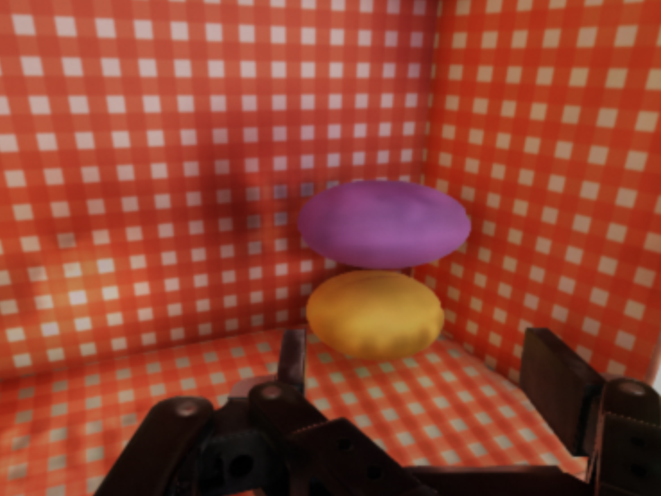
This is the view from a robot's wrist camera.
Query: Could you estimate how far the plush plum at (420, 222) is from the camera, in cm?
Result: Approximately 16.4 cm.
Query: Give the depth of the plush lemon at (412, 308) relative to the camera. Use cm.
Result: Close to 18.5 cm.
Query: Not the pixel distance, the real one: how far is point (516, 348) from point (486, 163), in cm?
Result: Close to 7.0 cm.
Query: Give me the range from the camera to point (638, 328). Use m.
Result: 0.156 m from the camera.
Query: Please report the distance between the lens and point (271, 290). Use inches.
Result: Depth: 8.2 in.
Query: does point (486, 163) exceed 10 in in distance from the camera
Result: no
